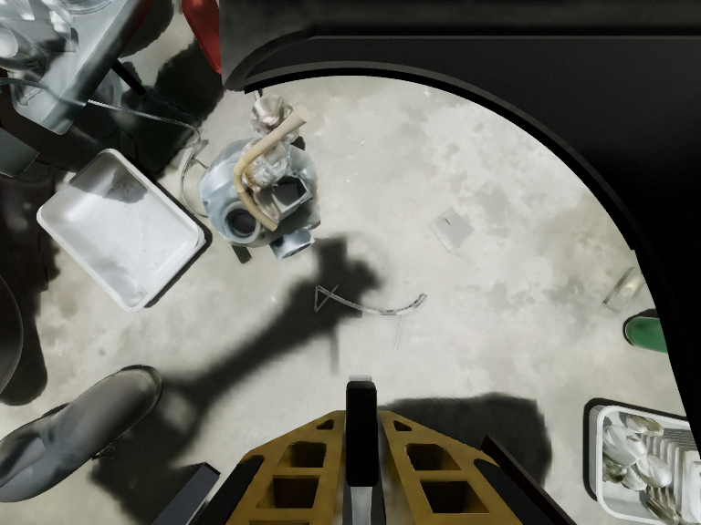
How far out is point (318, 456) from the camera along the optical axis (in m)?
0.064

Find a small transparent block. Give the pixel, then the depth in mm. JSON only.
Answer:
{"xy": [622, 294], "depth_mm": 467}

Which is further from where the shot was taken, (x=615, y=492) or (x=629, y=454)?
(x=615, y=492)

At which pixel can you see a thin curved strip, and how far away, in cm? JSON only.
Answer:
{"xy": [422, 297], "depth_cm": 46.7}

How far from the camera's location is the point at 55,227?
475 millimetres

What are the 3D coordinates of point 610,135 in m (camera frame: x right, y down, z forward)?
(0.014, -0.007, 0.012)

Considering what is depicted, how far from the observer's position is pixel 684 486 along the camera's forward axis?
1.206ft

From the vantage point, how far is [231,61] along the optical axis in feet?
0.042

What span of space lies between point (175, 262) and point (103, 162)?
273mm

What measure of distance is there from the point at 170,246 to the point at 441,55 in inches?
25.42

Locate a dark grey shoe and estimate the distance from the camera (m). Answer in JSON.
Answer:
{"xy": [23, 450], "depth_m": 0.417}

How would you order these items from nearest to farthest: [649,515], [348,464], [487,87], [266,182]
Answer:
[487,87]
[348,464]
[266,182]
[649,515]

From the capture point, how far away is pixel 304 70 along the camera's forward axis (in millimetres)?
13

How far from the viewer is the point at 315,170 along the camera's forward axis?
0.426 metres

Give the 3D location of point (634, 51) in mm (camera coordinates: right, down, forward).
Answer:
(17, -13, 13)

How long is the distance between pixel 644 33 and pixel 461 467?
0.250ft

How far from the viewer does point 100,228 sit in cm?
51.3

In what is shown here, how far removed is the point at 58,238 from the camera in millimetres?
464

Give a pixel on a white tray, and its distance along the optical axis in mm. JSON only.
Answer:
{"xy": [144, 255], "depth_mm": 504}

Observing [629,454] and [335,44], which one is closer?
[335,44]
